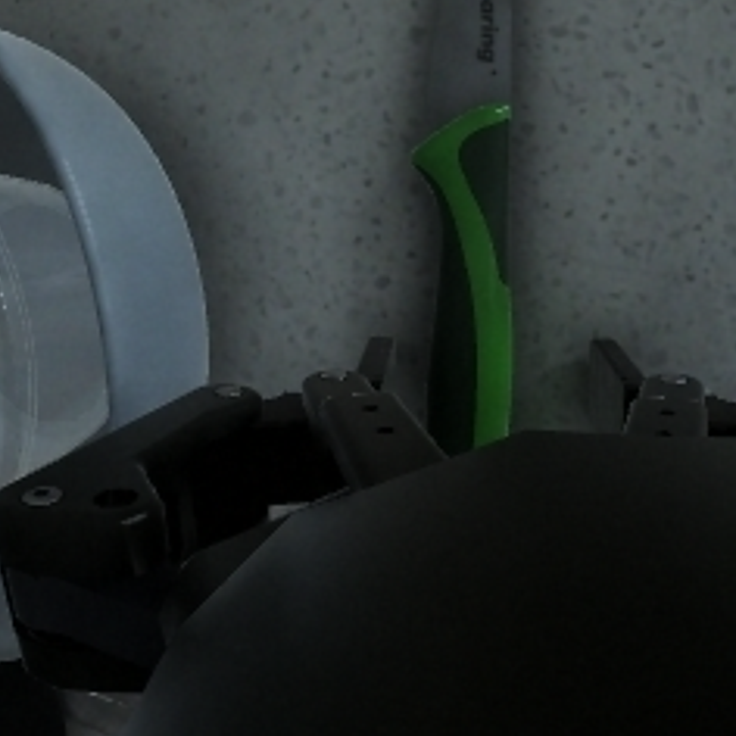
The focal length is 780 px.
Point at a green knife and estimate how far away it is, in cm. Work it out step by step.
Pixel: (466, 76)
Endpoints: (421, 124), (510, 124)
Size in the image = 510 − 421 = 89 px
Real size ≈ 2.2 cm
Distance = focal length × real size ÷ size in the image = 780 × 2.2 ÷ 89 = 19.3 cm
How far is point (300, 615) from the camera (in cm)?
3.7
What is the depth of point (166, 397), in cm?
16.2
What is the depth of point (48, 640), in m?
0.08
